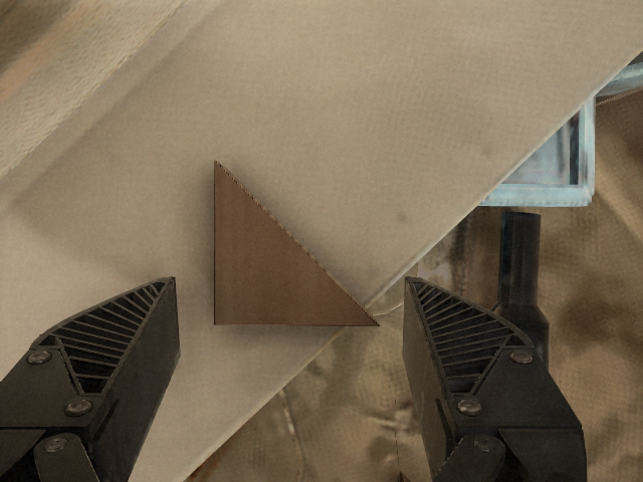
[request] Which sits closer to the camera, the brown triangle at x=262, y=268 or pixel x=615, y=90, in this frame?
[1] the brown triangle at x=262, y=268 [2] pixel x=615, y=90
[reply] [1] the brown triangle at x=262, y=268
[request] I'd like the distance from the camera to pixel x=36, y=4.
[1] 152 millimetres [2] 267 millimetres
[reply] [1] 152 millimetres
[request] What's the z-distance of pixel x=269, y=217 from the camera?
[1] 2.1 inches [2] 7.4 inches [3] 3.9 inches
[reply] [2] 7.4 inches
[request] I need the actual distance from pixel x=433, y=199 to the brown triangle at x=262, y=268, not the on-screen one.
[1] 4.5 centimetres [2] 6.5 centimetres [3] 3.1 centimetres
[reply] [2] 6.5 centimetres
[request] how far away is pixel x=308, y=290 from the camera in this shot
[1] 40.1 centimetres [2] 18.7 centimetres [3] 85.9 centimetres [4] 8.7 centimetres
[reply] [2] 18.7 centimetres
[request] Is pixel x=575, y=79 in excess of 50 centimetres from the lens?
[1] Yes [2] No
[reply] [2] No
